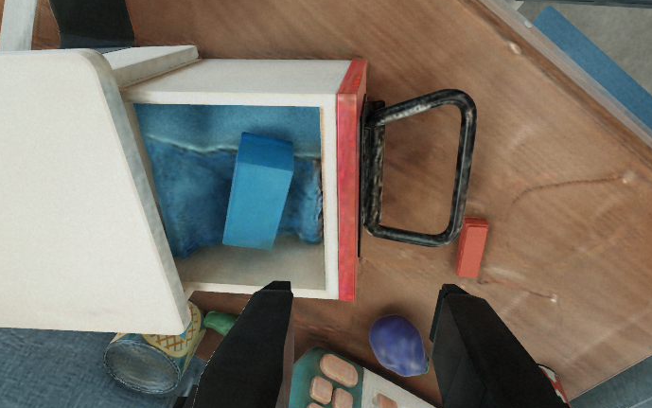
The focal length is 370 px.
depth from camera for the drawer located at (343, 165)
16.5 centimeters

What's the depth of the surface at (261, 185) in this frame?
18.7 centimeters

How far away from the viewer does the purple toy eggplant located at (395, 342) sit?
29.1 centimeters

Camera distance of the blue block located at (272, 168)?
18.1 centimeters

